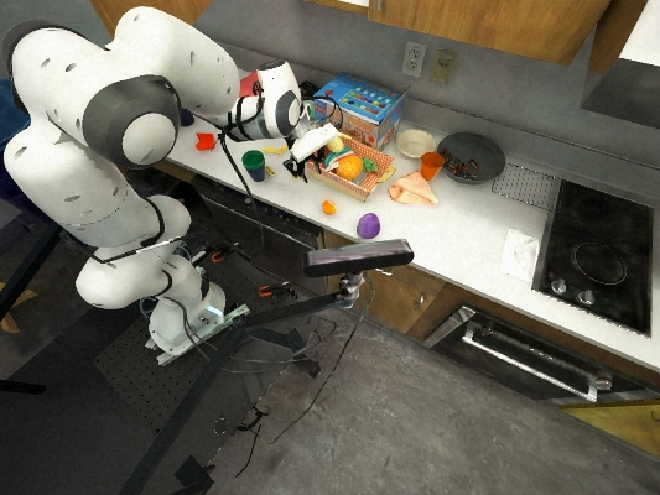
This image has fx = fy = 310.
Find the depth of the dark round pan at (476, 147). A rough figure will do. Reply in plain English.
Close to 121 centimetres.
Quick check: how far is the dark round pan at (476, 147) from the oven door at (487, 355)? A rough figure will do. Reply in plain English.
I'd say 85 centimetres.
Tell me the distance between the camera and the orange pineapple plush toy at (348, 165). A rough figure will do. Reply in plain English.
Its depth is about 105 centimetres.
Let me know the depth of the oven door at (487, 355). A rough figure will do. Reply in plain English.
Depth: 126 centimetres.
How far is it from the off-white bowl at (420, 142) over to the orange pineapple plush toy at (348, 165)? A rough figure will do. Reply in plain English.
approx 38 centimetres
